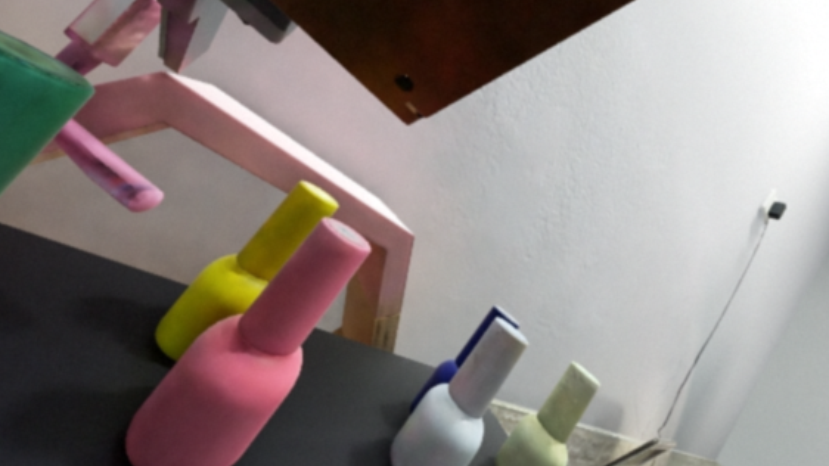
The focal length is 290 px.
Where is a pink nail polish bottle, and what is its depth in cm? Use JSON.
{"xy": [171, 446], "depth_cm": 7.4}
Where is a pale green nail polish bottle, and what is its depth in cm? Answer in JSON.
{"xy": [540, 460], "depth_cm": 15.9}
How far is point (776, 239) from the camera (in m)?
1.20
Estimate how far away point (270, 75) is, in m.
0.23
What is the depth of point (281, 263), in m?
0.12
